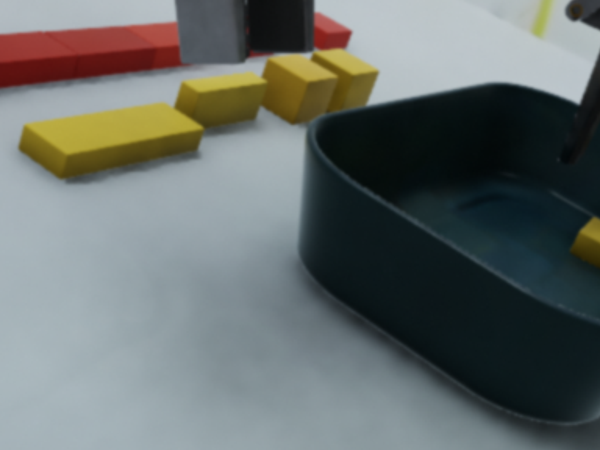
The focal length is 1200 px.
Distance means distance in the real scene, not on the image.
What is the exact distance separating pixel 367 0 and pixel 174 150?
0.411 meters

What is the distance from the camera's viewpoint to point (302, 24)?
378 millimetres

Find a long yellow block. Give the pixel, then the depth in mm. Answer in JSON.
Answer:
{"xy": [150, 138], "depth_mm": 526}

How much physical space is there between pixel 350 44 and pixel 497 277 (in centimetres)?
40.7

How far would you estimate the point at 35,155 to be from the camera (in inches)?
19.48

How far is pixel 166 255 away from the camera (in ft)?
1.526

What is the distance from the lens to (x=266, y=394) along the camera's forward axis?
0.405 meters

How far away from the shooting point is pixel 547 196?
2.122ft

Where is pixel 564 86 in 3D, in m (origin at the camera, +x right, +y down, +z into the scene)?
(0.195, -0.102, 0.886)

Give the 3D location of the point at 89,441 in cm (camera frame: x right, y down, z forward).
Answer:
(-6.2, 6.4, 35.2)

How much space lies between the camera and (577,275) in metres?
0.576

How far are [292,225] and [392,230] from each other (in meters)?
0.094

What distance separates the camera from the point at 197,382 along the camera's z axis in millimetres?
398

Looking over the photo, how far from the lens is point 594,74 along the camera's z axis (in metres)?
0.567
